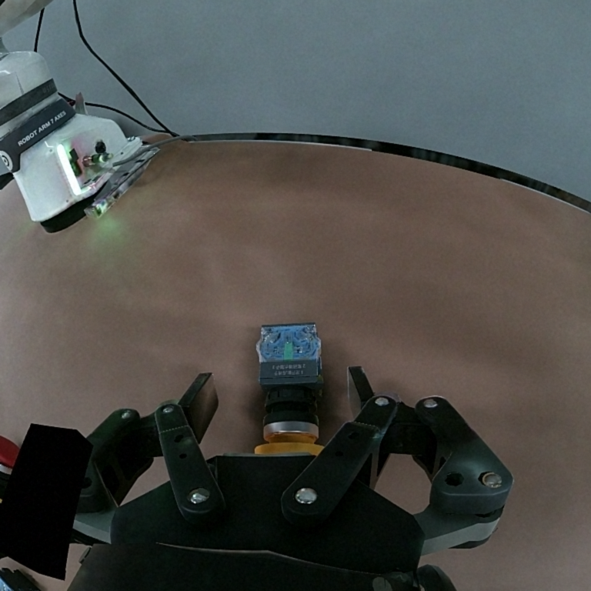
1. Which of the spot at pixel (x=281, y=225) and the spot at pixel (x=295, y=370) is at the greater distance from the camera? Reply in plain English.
Of the pair the spot at pixel (x=281, y=225) and the spot at pixel (x=295, y=370), the one farther out is the spot at pixel (x=281, y=225).
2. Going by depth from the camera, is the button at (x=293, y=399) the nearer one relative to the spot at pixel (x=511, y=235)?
Yes.
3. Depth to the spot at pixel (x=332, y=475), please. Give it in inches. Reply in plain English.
The spot at pixel (x=332, y=475) is at a depth of 2.6 inches.
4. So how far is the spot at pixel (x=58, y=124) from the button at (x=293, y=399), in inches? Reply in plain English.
Going straight from the spot at pixel (x=58, y=124) to the button at (x=293, y=399) covers 16.9 inches.
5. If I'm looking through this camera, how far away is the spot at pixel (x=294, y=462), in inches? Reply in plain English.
From the lens, the spot at pixel (x=294, y=462) is about 3.2 inches away.
